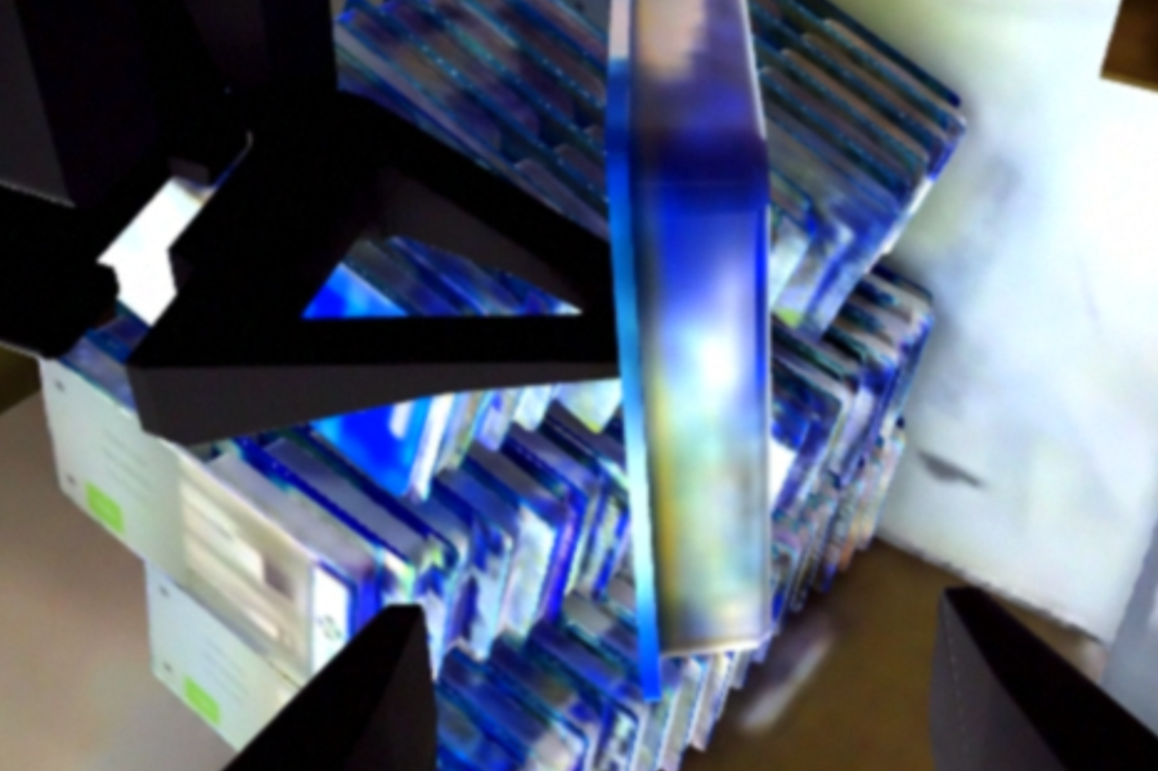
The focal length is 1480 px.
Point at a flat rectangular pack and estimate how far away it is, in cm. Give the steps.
Location: (672, 60)
Edge pixels: (616, 317), (769, 308)
Apparent size = √((769 − 616)² + (317 − 308)²) = 153 px
Actual size ≈ 1.4 cm
Distance from the camera = focal length × actual size ÷ apparent size = 1480 × 1.4 ÷ 153 = 13.5 cm
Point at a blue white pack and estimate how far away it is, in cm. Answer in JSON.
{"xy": [498, 558], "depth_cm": 46.3}
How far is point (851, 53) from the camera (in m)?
0.531
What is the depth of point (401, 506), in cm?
45.2
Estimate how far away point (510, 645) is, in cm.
50.9
